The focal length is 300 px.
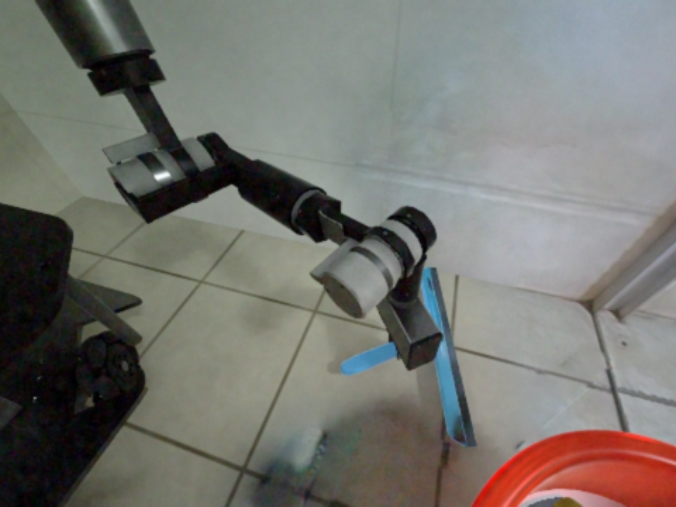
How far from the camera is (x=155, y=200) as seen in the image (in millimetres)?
388

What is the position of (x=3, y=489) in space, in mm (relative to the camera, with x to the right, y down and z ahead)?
(-392, 280, 382)

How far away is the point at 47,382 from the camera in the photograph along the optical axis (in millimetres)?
468

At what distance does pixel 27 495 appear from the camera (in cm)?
37.6

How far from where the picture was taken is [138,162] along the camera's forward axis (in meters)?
0.400

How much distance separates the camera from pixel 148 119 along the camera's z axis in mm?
394

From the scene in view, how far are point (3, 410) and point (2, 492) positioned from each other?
9.8 centimetres

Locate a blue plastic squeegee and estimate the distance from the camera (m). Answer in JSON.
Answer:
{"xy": [455, 410], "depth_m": 0.453}

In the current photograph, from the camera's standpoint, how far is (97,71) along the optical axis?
1.158ft

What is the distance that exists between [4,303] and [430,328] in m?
0.465

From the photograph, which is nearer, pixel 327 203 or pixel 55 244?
pixel 327 203

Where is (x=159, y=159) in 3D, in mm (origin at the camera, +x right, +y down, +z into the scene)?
(-229, -122, 406)

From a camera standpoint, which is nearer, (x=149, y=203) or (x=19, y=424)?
(x=149, y=203)

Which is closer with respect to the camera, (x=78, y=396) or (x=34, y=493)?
(x=34, y=493)

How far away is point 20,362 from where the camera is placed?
49.3 cm

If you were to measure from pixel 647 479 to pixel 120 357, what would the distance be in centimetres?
69.4

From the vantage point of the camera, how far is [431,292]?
60.4 cm

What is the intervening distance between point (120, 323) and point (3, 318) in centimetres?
14.8
